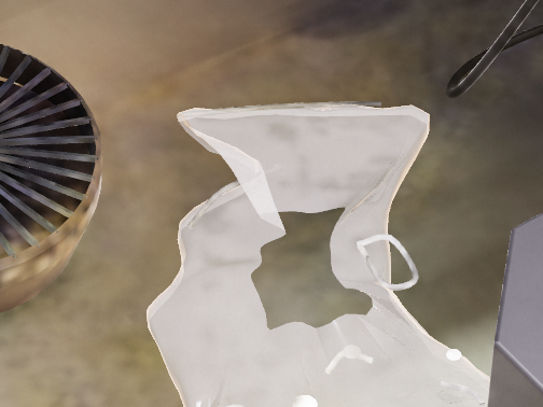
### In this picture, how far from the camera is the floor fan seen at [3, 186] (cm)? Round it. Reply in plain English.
Estimated at 178 cm.

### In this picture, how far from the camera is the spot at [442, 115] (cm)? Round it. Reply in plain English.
Estimated at 192 cm.

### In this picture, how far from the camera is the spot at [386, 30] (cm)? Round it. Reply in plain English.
Estimated at 198 cm.

